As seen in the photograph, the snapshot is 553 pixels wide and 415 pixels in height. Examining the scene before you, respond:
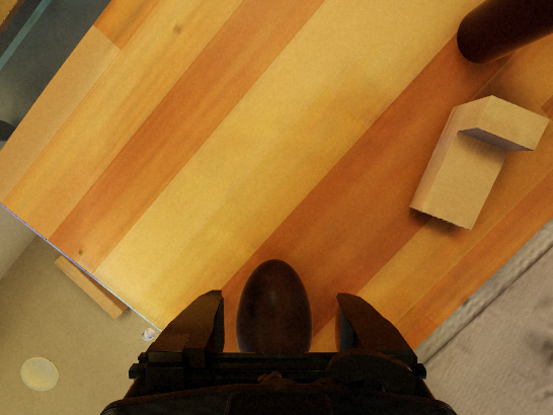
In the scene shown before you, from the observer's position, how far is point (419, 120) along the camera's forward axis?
6.59 inches

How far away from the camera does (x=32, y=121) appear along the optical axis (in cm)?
16.9

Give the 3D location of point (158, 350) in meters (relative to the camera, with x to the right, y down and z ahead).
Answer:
(-0.038, 0.047, 0.104)

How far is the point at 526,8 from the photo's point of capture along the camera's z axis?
117mm

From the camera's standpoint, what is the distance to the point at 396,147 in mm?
170

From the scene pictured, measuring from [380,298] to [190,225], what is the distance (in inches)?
4.54

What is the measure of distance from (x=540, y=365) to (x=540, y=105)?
0.128 meters

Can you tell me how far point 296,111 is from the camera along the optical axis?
16.7 centimetres

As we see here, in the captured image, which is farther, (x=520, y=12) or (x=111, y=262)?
(x=111, y=262)

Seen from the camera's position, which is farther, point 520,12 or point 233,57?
point 233,57

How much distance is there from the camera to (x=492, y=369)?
0.463ft

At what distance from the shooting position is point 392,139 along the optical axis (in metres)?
0.169

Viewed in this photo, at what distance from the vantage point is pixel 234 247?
178 mm

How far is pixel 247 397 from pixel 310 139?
124 millimetres

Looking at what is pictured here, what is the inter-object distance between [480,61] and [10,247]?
34.0 cm

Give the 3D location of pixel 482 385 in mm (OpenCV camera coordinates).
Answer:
(92, 79, 140)

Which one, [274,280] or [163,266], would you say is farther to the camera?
[163,266]
